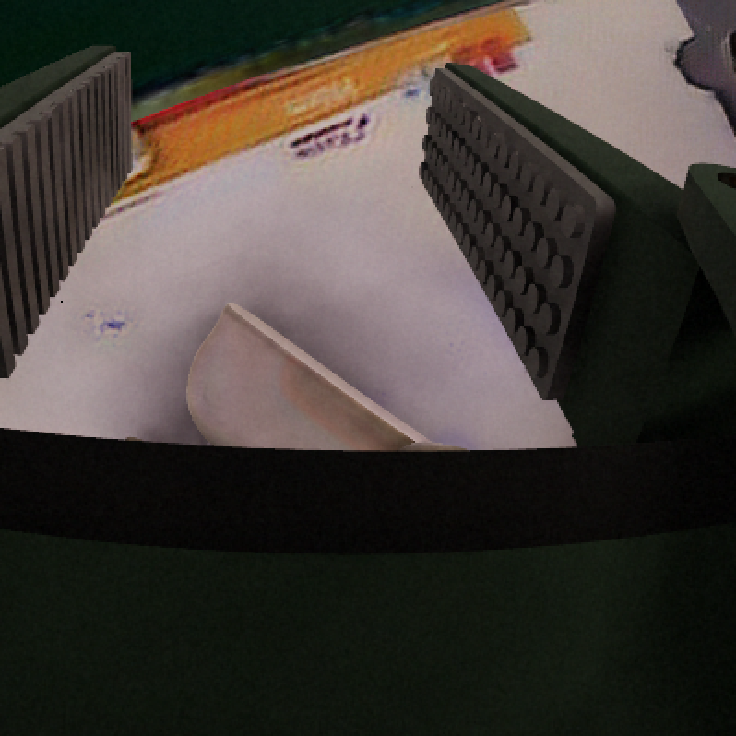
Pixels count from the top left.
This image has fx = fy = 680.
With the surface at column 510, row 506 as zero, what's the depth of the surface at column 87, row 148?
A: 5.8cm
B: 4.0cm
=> A: 5.8cm
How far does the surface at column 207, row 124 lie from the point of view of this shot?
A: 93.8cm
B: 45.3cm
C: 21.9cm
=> C: 21.9cm
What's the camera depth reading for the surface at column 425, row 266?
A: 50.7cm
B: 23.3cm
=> B: 23.3cm
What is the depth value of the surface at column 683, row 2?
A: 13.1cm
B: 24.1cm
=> B: 24.1cm
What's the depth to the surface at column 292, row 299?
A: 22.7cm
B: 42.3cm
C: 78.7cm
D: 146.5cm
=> A: 22.7cm
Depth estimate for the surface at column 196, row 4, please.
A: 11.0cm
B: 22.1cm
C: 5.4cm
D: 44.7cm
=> B: 22.1cm
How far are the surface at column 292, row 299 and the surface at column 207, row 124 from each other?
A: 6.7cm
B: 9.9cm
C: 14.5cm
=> A: 6.7cm
